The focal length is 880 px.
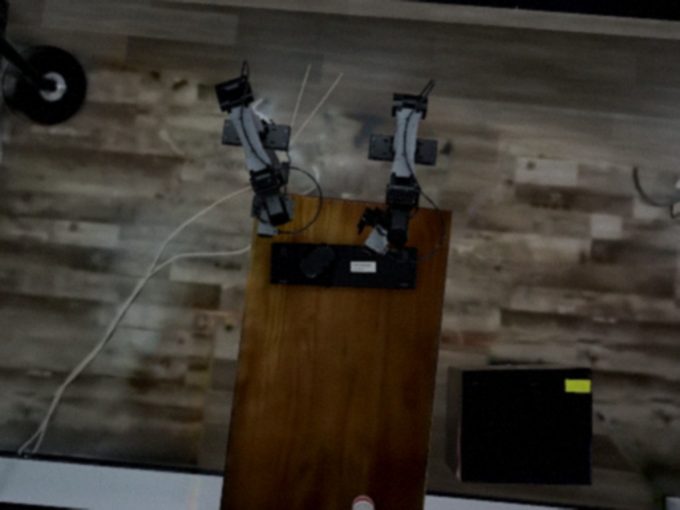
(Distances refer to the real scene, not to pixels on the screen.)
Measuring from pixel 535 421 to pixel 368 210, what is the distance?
0.982 m

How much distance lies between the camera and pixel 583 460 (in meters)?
2.871

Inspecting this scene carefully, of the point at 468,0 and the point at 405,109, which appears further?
the point at 468,0

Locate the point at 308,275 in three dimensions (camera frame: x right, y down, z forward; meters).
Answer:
(-0.094, 0.062, 2.656)

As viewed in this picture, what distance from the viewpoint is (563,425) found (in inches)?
113.60

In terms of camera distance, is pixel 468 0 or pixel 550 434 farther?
pixel 468 0

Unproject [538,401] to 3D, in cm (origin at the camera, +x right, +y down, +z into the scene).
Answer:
(65.1, 48.1, 289.7)

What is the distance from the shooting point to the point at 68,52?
3573 millimetres

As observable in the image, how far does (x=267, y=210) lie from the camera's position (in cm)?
244.7

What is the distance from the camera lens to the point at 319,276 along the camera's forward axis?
268.4 centimetres

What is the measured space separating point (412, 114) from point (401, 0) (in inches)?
56.36

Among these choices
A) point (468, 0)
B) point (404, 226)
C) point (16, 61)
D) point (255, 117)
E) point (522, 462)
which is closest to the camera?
point (404, 226)

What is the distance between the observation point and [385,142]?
8.962ft

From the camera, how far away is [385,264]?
105.43 inches

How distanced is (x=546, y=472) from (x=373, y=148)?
1.189 meters

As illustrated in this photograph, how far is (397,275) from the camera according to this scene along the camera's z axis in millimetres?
2679

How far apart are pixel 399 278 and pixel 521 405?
2.076 ft
